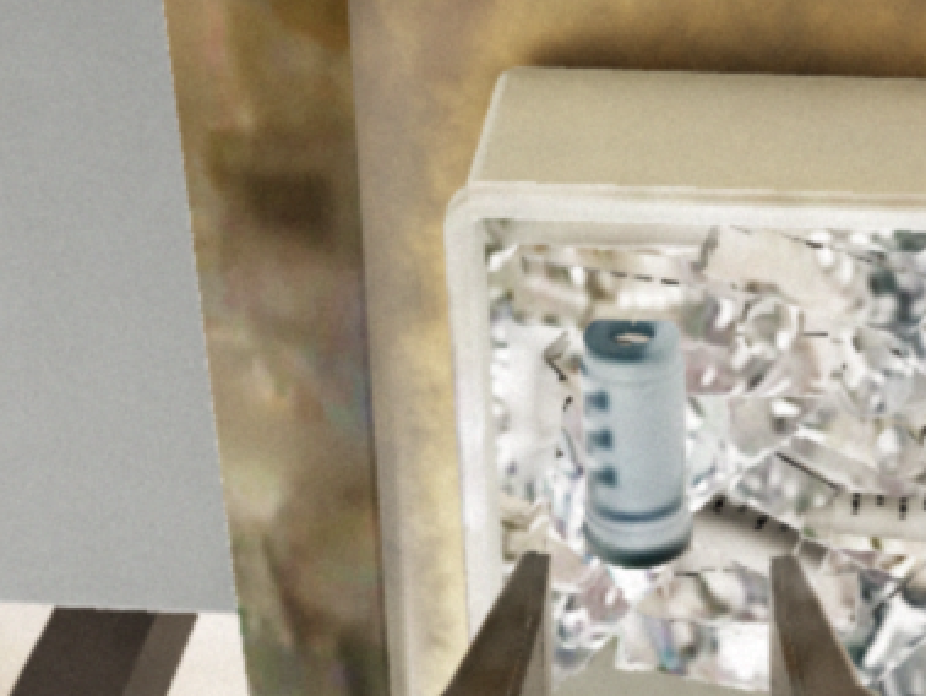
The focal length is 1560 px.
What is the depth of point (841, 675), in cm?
14.0
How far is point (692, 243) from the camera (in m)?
0.185
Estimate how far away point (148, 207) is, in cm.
53.4
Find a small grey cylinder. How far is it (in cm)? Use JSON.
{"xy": [638, 523], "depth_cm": 19.1}
